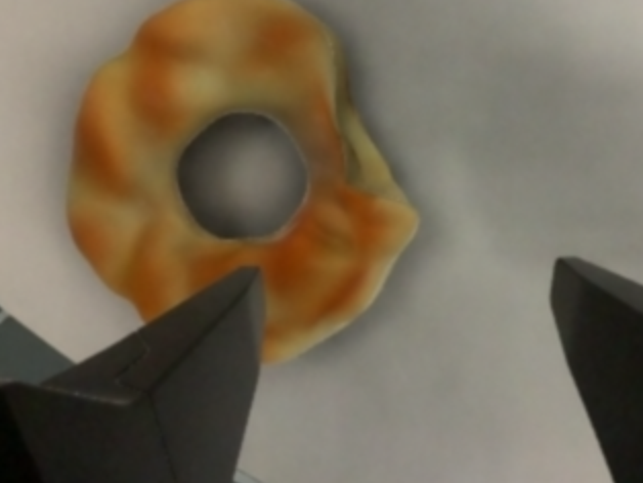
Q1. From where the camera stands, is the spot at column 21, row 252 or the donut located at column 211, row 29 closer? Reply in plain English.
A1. Looks like the donut located at column 211, row 29.

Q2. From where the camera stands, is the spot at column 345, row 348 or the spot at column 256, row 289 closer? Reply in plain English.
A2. Looks like the spot at column 256, row 289.

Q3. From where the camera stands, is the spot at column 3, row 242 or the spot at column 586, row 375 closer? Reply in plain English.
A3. Looks like the spot at column 586, row 375.

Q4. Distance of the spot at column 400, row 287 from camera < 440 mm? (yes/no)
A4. yes

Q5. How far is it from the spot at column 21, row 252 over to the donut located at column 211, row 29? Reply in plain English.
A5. About 107 mm apart.

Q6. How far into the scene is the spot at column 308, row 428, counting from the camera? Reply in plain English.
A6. Estimated at 193 mm.

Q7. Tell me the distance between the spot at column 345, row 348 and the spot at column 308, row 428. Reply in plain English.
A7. Close to 34 mm.

